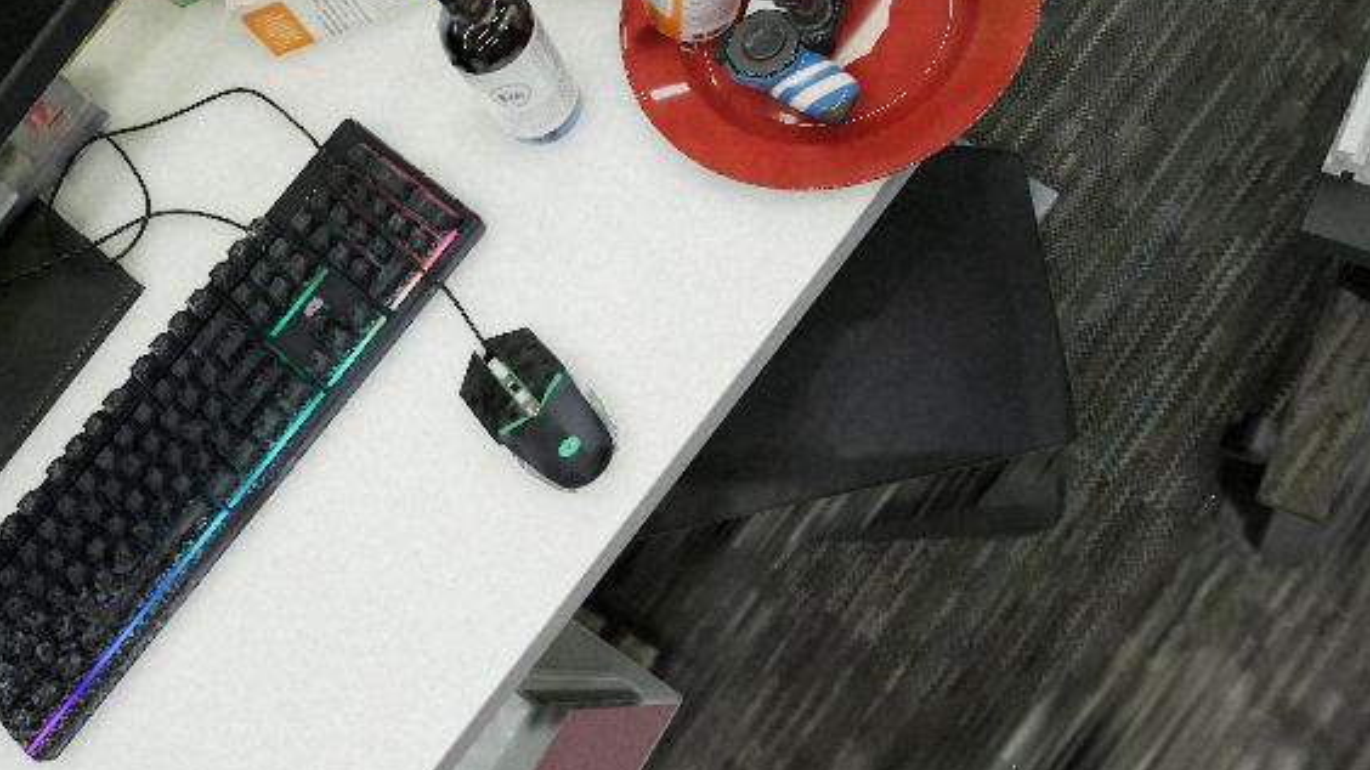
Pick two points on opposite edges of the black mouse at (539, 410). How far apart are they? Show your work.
Physical size ≈ 5.6 cm
Opposite edges: (505, 445), (574, 376)
Apparent size = √((574 - 505)² + (445 - 376)²) = 98 px
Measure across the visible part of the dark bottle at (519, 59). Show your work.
Physical size ≈ 5.6 cm
Opposite edges: (476, 92), (551, 36)
Apparent size = √((551 - 476)² + (92 - 36)²) = 94 px
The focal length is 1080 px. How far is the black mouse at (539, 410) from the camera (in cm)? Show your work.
Depth = focal length × physical size / apparent size = 1080 × 5.6 / 98 = 61.7 cm
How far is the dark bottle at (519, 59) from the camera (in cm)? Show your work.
Depth = focal length × physical size / apparent size = 1080 × 5.6 / 94 = 64.3 cm
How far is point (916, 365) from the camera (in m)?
1.262
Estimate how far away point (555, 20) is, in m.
0.735
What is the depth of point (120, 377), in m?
0.746
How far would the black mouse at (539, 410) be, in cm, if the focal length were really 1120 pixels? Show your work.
Depth = focal length × physical size / apparent size = 1120 × 5.6 / 98 = 64.0 cm
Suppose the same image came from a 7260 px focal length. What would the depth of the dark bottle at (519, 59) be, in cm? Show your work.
Depth = focal length × physical size / apparent size = 7260 × 5.6 / 94 = 432.5 cm
